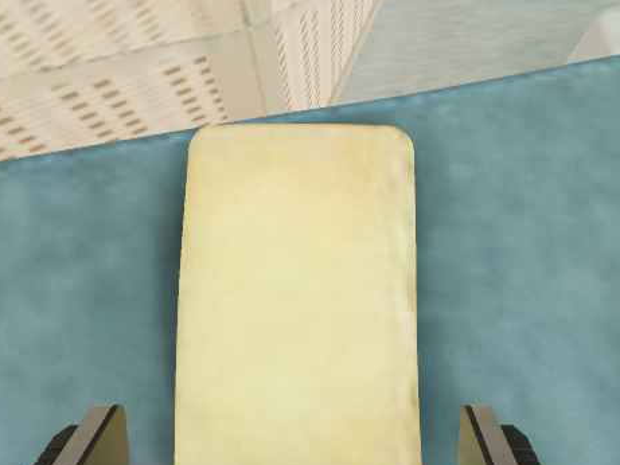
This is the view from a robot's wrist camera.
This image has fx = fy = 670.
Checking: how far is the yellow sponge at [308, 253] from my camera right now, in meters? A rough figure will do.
0.20 m
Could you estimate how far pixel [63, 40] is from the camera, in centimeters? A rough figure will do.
43 cm
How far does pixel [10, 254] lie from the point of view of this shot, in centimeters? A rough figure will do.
24 cm
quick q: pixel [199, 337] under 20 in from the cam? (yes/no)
yes
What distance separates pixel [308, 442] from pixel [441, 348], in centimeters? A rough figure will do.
6 cm
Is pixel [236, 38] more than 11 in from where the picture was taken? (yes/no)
yes
